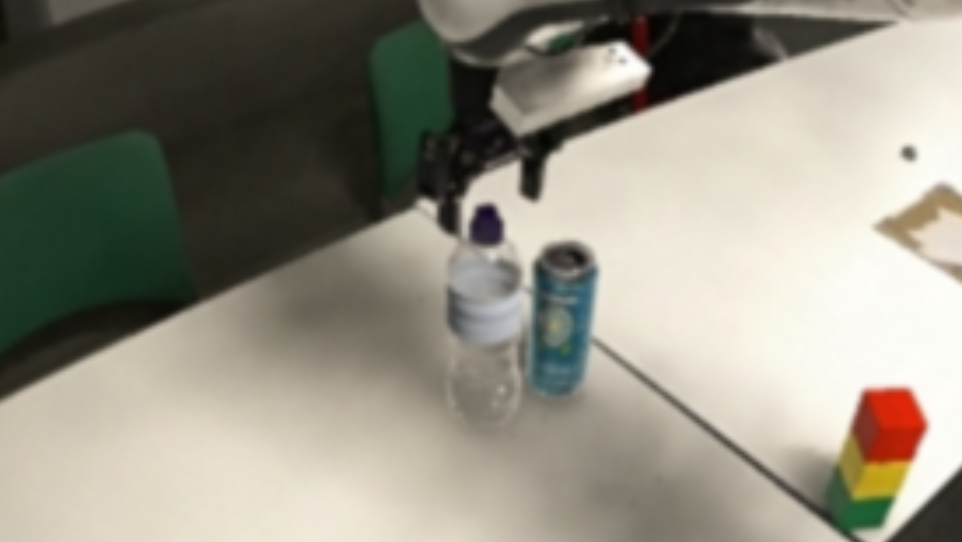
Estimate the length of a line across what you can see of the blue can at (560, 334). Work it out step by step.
Physical size ≈ 16.4 cm
Endpoints: (556, 394), (567, 241)
Size in pixels = √((567 - 556)² + (394 - 241)²) = 153 px
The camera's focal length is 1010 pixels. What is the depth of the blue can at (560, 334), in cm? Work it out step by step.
Distance = focal length · physical size / size in pixels = 1010 · 16.4 / 153 = 108.3 cm
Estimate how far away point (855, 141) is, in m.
1.558
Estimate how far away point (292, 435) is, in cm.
100.2
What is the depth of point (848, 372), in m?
1.150
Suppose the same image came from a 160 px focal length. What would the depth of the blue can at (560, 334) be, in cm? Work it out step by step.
Distance = focal length · physical size / size in pixels = 160 · 16.4 / 153 = 17.2 cm
